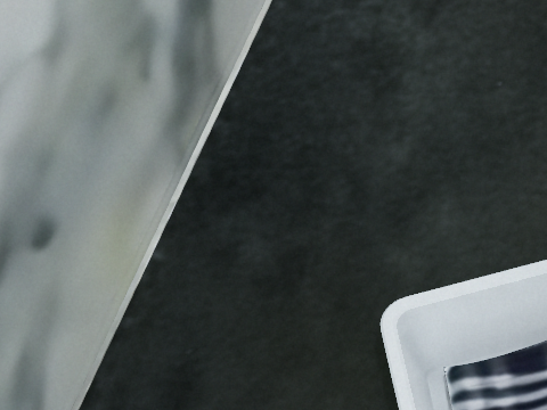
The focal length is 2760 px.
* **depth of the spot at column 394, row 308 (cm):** 156
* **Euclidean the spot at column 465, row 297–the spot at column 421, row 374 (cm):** 5
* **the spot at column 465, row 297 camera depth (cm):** 155
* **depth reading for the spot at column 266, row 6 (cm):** 180
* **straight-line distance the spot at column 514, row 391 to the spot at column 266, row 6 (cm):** 38
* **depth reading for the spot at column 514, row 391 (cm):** 154
